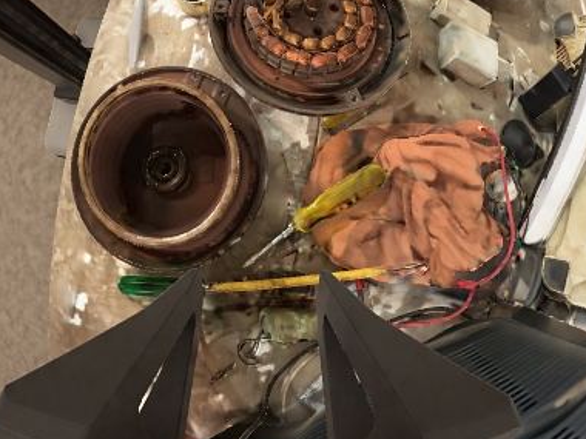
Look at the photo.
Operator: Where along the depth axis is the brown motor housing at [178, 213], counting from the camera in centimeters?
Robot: 32.8
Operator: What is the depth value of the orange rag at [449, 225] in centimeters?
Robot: 29.5
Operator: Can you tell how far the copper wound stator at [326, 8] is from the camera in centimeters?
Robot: 27.5
